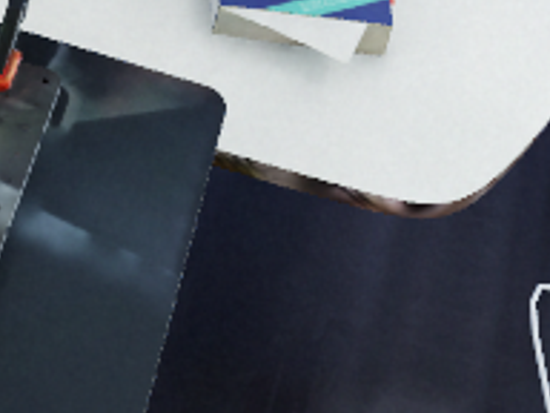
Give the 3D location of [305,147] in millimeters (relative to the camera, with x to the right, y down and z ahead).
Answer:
(29, -57, 1352)

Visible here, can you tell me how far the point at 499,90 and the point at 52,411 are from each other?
66.2 cm

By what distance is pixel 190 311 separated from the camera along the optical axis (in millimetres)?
2088

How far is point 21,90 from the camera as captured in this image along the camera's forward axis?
1.11 meters

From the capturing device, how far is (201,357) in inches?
80.80

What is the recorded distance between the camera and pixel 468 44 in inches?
58.14

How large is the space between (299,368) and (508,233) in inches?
18.10

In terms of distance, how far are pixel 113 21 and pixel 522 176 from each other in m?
1.16

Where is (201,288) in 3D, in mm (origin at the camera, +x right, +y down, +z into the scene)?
(-110, 122, 2113)

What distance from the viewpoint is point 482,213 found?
231.3 centimetres

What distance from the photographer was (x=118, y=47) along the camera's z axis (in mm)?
1364

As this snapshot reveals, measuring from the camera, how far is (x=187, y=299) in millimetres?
2097

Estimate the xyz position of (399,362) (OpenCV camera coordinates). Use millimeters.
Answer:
(190, 236, 2125)

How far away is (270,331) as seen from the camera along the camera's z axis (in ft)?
6.89

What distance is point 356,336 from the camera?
2.13 metres
